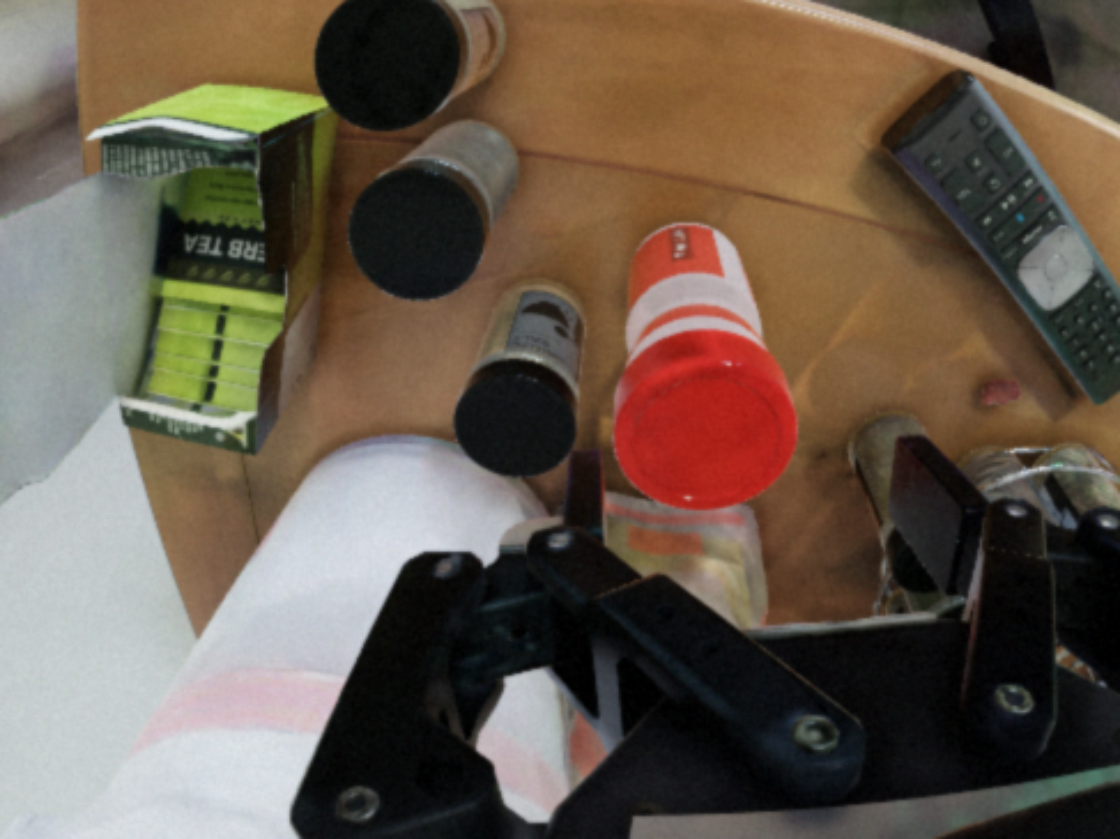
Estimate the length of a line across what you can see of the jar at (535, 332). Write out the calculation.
Actual size: about 4.0 cm
Opposite edges: (488, 325), (583, 341)
Size in pixels = sqrt((583 - 488)^2 + (341 - 325)^2) = 96 px
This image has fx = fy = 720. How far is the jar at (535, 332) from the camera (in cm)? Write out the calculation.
Depth = focal length * actual size / size in pixels = 720 * 4.0 / 96 = 30.0 cm
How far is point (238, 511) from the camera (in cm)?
39.4
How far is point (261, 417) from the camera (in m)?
0.263
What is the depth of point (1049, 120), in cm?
25.8
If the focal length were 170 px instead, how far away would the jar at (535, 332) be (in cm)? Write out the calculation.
Depth = focal length * actual size / size in pixels = 170 * 4.0 / 96 = 7.1 cm
